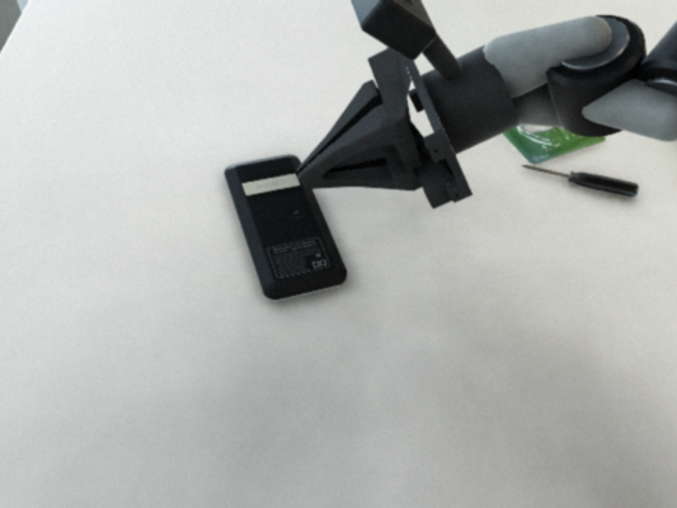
What distance is the black screwdriver at <616, 183> from the camera at, in mm?
Approximately 549 mm.
From this vantage point, how far off is the black rounded slab at <286, 257>, in mm?
Estimated at 483 mm.
Say the depth of the point at <81, 53>. Report lengths in mm.
The camera is 630 mm from the point at <81, 53>.
1000 mm: is the point at <508, 339> farther than that from the camera? Return a boolean.
False
how far behind the point at <487, 103>, depth-wise, is the point at <202, 70>, in mm?
It's 186 mm deeper.
Depth check: which is nearer the camera, the point at <188, 46> or the point at <33, 440>?
The point at <33, 440> is in front.
From the camera, how far is the point at <309, 457>, in mm?
Looks like 406 mm.
